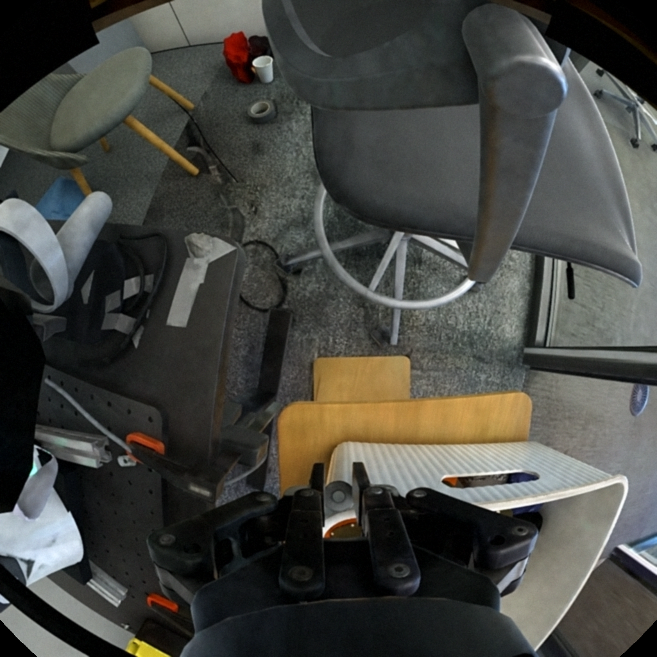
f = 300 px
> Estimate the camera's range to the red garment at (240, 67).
around 97.0 cm
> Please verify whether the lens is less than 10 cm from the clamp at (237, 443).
no
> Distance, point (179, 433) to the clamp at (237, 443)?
around 6.2 cm
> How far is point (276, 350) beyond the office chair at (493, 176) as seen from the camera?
around 81.7 cm
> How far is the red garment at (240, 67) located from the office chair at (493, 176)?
around 149.5 cm
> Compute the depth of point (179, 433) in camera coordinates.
around 23.7 cm
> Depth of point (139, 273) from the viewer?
around 23.5 cm
